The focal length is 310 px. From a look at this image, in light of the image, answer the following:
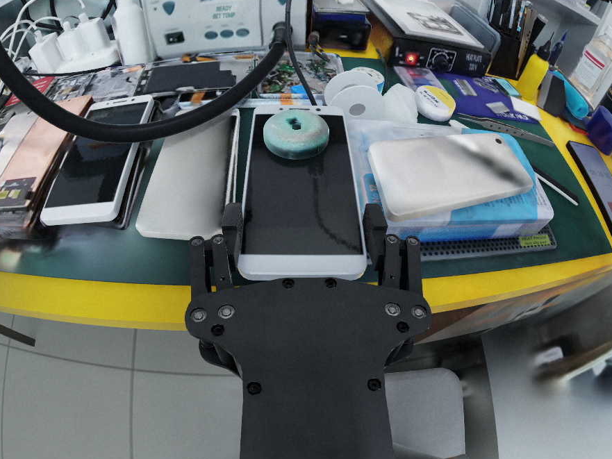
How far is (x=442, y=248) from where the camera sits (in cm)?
22.5

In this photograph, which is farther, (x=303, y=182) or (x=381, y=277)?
(x=303, y=182)

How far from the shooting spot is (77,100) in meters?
0.258

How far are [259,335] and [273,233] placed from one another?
0.071 m

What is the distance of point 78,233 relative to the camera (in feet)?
0.703

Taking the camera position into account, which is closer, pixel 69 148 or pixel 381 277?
pixel 381 277

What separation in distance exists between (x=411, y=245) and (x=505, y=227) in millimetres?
137

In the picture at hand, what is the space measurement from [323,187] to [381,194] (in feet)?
0.152

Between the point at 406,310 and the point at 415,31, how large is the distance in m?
0.374

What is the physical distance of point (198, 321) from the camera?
0.102m

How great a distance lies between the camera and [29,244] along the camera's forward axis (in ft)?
0.669

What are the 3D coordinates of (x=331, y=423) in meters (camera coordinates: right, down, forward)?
(0.008, 0.056, 0.078)

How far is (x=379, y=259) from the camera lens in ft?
0.460

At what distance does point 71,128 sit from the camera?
0.187m

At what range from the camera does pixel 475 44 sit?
0.334m

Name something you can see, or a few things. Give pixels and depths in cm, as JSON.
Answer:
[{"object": "grey perforated mat", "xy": [488, 246], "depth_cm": 22.9}, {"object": "preheater plate", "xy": [422, 49], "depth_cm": 34.0}, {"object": "silver phone", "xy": [423, 180], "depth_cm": 20.6}]

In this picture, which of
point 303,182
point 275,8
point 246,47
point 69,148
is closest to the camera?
point 303,182

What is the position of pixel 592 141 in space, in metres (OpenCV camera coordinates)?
(0.473, -0.137, 0.342)
